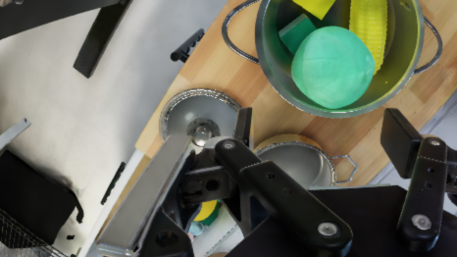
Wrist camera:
More than 9 centimetres wide: is that true of the green toy @ (x=341, y=72)? Write 1 for yes and 0 for no. Answer: 0
What's the distance to the green toy @ (x=341, y=72) from the camera position? [cm] Just the number. Answer: 22.0
